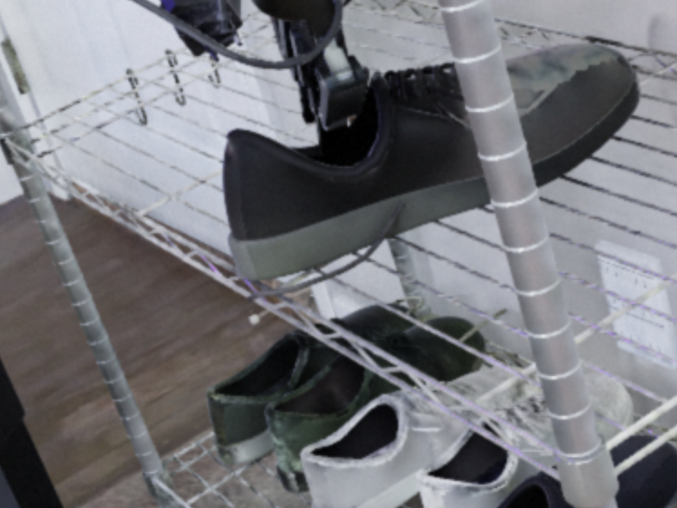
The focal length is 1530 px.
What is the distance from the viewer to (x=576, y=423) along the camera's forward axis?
799 millimetres

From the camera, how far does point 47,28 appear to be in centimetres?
261.6

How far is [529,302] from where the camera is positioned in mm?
768

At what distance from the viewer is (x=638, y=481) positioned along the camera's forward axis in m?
1.39

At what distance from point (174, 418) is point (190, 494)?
211mm

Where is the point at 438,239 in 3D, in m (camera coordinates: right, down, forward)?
(0.118, -0.017, 1.810)

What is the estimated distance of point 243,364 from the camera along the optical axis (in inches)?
87.17

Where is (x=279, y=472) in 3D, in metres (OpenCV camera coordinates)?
(-0.062, 0.232, 1.616)

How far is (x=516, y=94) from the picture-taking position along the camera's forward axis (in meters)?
1.08

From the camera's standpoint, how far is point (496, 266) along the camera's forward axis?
172.7 cm

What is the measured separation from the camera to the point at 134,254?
8.731ft
